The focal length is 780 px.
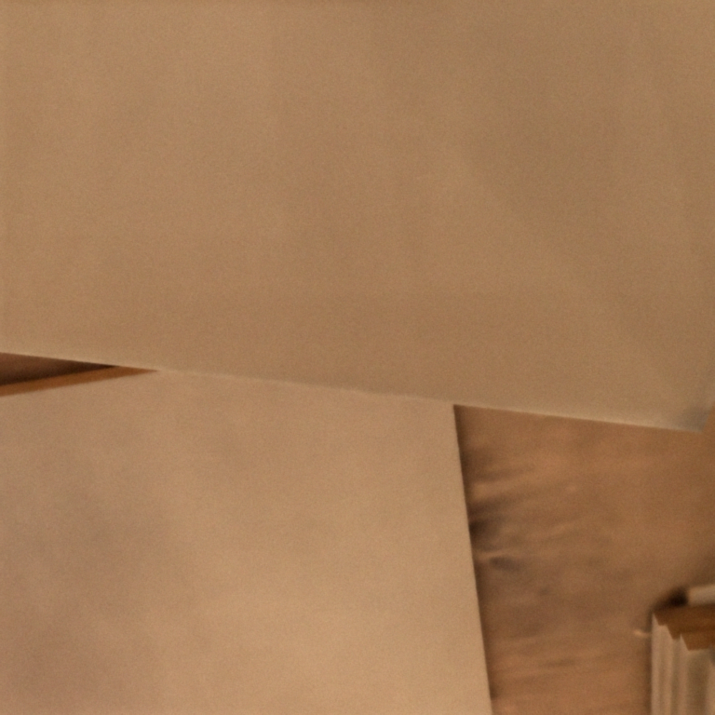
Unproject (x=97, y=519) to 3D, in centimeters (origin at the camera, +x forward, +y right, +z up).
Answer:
(35.3, -11.7, -7.3)

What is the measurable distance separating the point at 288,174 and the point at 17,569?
0.356 m

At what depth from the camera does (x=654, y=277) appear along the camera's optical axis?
0.068 meters

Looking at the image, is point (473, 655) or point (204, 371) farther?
point (473, 655)

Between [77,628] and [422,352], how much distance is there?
36.9 centimetres

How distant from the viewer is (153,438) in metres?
0.333

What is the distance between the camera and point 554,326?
0.230 ft

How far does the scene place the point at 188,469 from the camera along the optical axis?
13.44 inches

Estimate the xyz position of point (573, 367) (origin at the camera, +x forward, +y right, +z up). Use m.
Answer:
(0.072, 0.020, -0.001)

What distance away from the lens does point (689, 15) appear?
2.28 inches

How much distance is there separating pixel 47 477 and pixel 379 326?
1.011 feet

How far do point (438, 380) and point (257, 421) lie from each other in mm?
264

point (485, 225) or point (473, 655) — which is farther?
point (473, 655)

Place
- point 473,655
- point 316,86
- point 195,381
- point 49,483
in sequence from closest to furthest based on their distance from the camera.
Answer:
1. point 316,86
2. point 195,381
3. point 49,483
4. point 473,655

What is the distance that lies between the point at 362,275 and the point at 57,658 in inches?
15.43

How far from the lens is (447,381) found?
0.239 ft

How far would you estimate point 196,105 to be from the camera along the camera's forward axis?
61mm

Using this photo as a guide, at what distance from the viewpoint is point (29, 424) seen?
1.076ft

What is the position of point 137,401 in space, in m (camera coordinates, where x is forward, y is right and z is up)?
(0.325, -0.091, -0.018)

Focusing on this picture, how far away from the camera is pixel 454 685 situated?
1.352 ft

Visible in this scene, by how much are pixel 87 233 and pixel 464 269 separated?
0.106 ft

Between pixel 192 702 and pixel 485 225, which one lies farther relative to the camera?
pixel 192 702

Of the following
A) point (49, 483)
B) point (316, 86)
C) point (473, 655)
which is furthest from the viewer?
point (473, 655)
